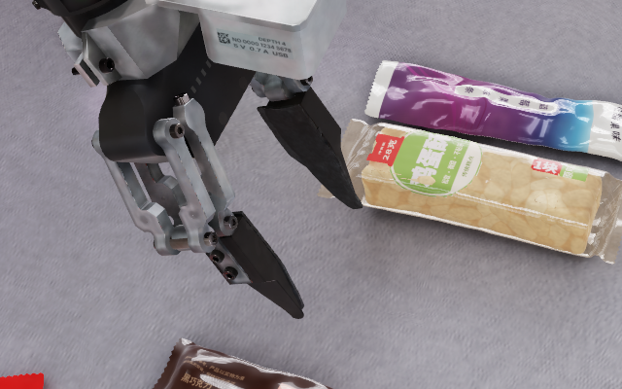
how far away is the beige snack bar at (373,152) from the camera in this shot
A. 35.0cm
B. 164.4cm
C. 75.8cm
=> C
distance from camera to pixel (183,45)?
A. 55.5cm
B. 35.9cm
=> A
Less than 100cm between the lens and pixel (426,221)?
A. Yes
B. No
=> A
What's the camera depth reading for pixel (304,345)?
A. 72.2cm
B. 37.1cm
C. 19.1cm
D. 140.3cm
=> A
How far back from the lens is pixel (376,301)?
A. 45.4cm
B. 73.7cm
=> B
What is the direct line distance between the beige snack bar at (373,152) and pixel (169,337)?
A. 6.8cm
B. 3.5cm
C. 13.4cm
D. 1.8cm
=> C
